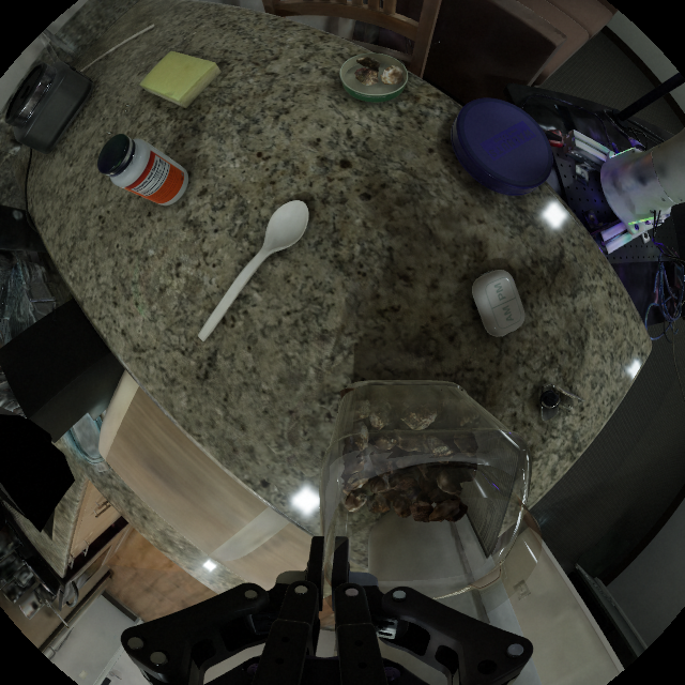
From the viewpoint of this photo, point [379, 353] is 27.9 cm away.
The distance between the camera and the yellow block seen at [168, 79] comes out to 23.1 cm.
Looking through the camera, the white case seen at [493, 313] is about 24.4 cm away.
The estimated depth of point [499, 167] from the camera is 22.5 cm.
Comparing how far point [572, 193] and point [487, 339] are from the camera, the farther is point [572, 193].
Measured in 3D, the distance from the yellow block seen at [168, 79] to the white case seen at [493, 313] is 48.0 cm.
